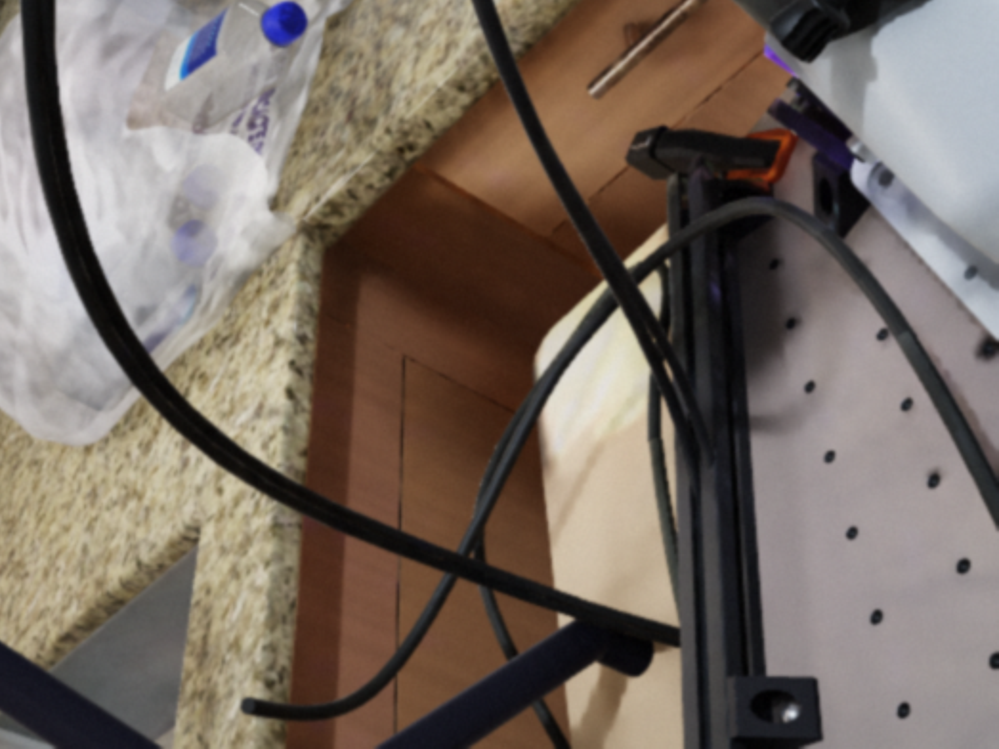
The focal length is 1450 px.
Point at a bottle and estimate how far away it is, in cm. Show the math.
Location: (209, 69)
Opposite edges: (196, 31), (251, 101)
Apparent span = √((251 − 196)² + (101 − 31)²) = 89 px
Actual span ≈ 7.2 cm
Distance = focal length × actual span ÷ apparent span = 1450 × 7.2 ÷ 89 = 117.3 cm
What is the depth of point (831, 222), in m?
0.66
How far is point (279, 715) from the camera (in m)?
0.62
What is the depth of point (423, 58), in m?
0.94
